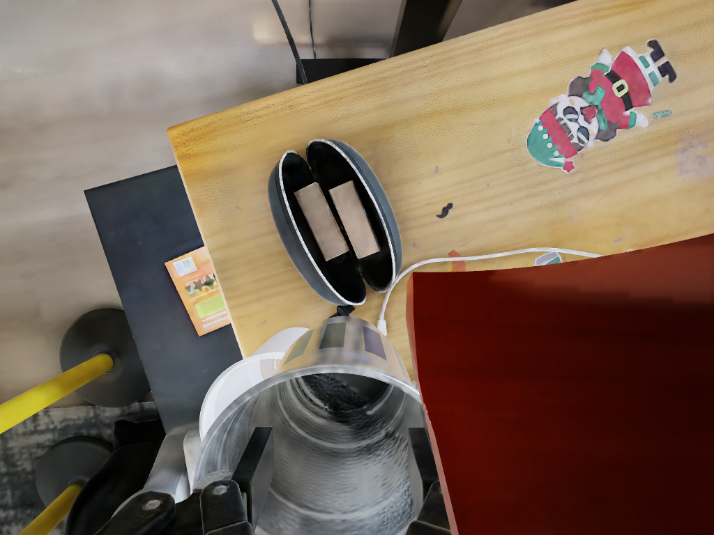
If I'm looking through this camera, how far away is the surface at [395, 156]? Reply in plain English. That's 43.4 centimetres.
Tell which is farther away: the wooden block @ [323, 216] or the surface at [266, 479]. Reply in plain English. That would be the wooden block @ [323, 216].
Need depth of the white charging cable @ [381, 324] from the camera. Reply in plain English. About 44.6 centimetres from the camera.
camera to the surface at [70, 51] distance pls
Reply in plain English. It's about 130.1 centimetres away.
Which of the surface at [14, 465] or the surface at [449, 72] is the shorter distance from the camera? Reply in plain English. Looks like the surface at [449, 72].
